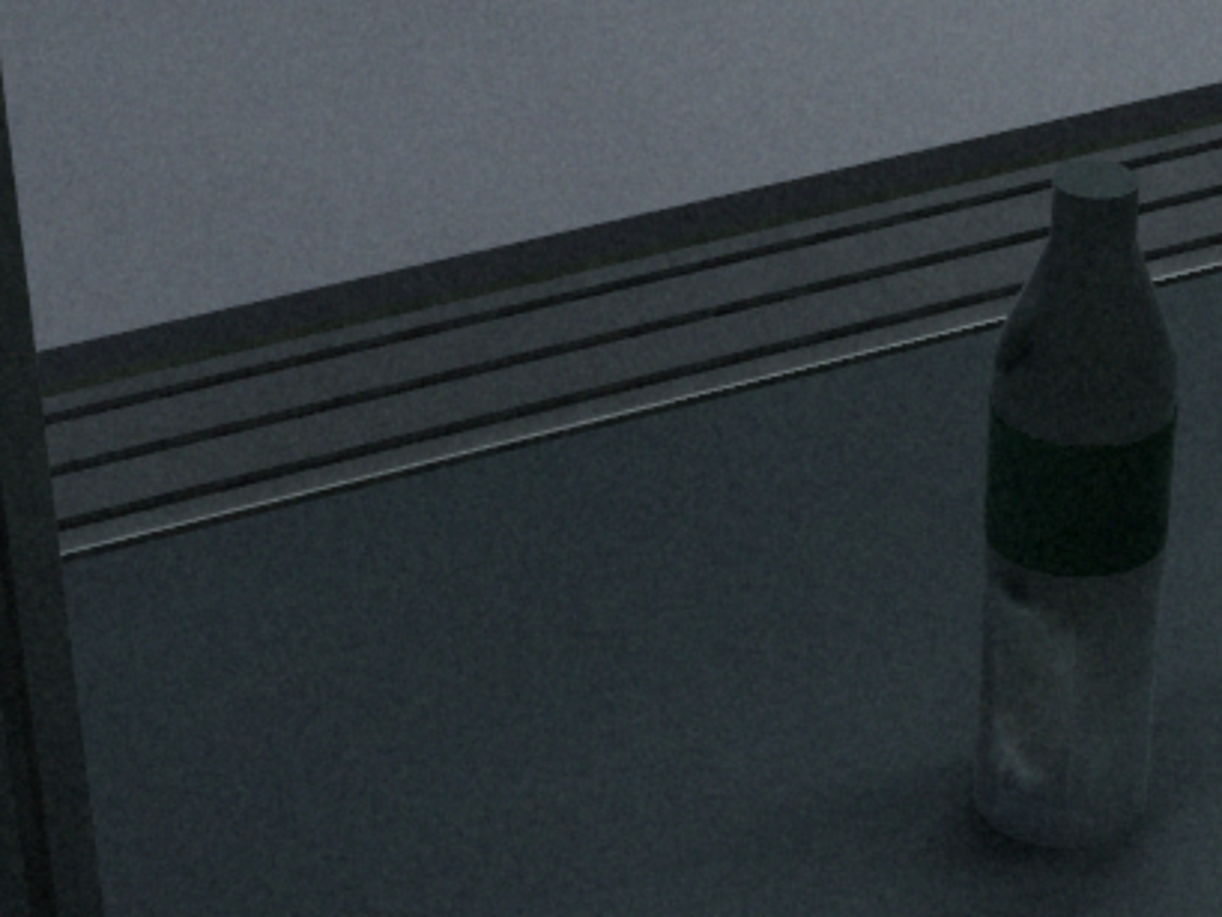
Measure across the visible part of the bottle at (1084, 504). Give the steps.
True size ≈ 4.4 cm
Opposite edges: (986, 497), (1171, 511)
Size in the image = √((1171 - 986)² + (511 - 497)²) = 186 px
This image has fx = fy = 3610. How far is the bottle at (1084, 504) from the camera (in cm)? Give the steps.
Depth = focal length · true size / size in the image = 3610 · 4.4 / 186 = 85.4 cm
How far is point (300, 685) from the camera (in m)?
0.96
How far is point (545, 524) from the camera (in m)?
1.03
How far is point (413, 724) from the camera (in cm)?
94.9
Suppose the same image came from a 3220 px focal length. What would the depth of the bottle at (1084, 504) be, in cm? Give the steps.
Depth = focal length · true size / size in the image = 3220 · 4.4 / 186 = 76.2 cm
